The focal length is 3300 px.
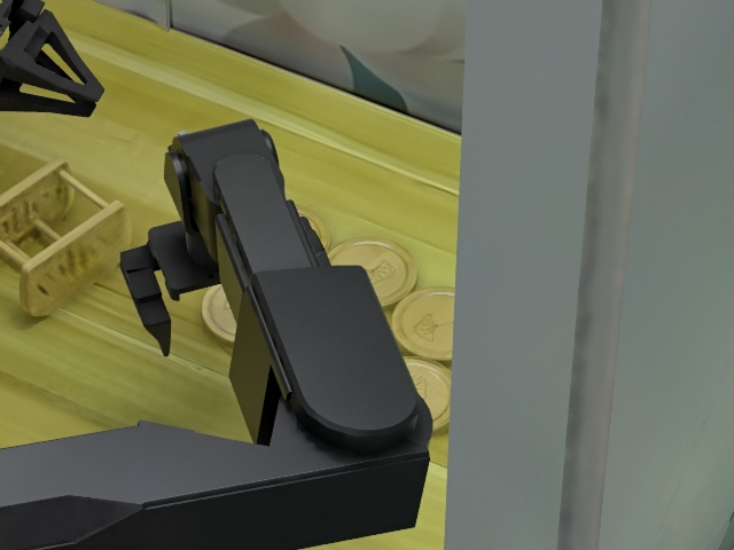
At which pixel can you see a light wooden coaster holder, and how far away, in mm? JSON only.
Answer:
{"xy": [69, 268], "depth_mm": 2598}

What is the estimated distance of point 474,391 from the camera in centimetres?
178.2

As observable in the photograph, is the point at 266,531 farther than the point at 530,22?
Yes

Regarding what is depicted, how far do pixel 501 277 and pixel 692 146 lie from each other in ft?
0.99

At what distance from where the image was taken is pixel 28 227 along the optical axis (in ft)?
8.69

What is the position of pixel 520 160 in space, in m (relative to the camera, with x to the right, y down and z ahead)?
(0.079, -0.059, 1.703)

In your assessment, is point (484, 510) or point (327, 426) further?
point (327, 426)

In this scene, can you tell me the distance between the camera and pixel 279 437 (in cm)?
207.8

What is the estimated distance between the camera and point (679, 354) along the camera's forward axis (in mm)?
2183

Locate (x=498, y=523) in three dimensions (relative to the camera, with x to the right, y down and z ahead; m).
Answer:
(0.077, 0.145, 1.927)

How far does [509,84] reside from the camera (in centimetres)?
164.0

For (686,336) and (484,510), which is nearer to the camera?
(484,510)

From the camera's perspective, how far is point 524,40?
1.64 m

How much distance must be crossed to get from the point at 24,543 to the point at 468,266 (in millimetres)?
433

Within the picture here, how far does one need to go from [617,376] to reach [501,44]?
0.49m

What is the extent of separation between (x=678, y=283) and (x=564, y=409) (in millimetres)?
179

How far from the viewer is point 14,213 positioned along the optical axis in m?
2.62

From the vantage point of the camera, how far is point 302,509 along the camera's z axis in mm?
2071
